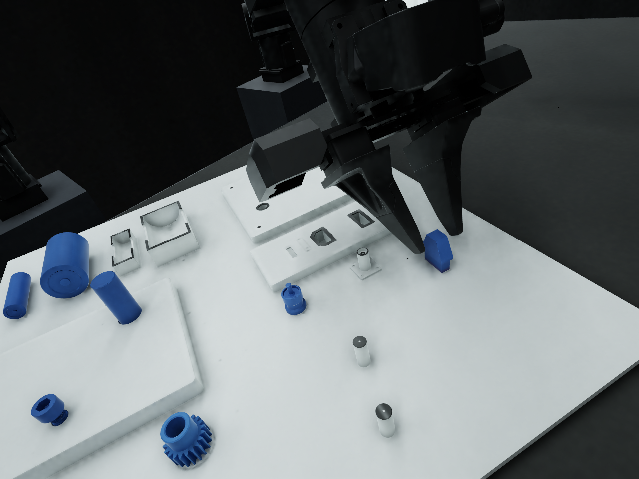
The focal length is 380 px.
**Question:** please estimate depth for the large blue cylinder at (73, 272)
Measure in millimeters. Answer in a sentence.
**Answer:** I'd estimate 309mm.

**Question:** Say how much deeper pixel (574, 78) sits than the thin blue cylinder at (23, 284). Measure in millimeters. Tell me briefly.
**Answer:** 148mm farther.

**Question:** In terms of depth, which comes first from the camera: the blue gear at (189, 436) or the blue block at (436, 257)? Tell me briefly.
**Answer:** Closer: the blue gear

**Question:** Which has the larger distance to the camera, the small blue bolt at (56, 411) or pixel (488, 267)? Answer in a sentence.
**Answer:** Pixel (488, 267) sits farther back.

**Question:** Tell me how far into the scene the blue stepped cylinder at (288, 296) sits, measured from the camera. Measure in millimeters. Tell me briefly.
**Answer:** Estimated at 250mm.

